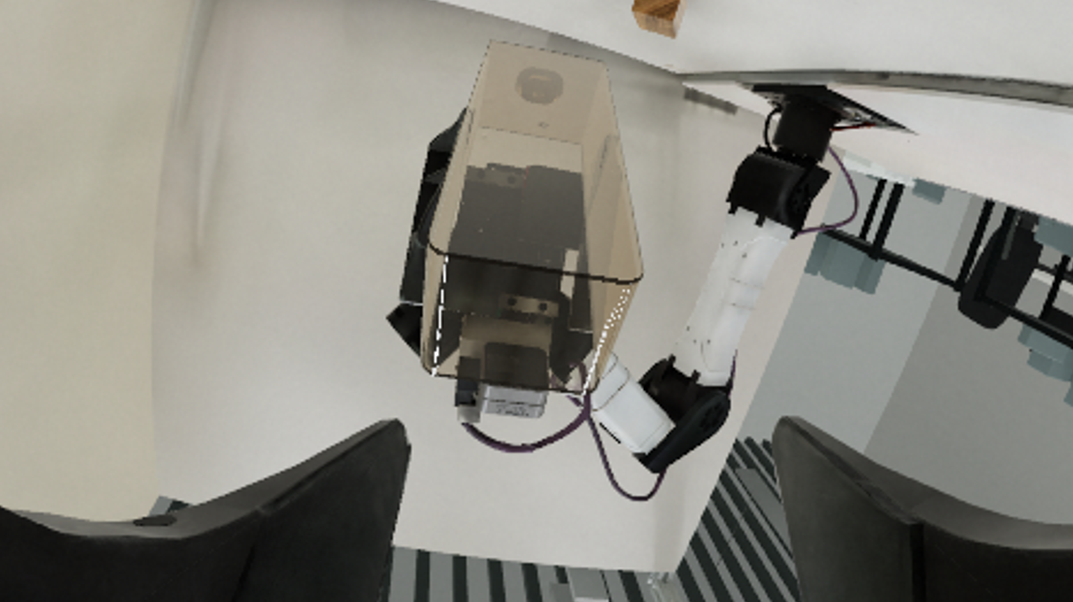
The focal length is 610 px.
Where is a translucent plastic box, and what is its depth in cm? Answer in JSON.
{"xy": [506, 283], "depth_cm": 20.2}
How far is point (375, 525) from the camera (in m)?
0.12
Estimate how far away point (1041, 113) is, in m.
0.30
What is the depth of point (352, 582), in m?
0.11
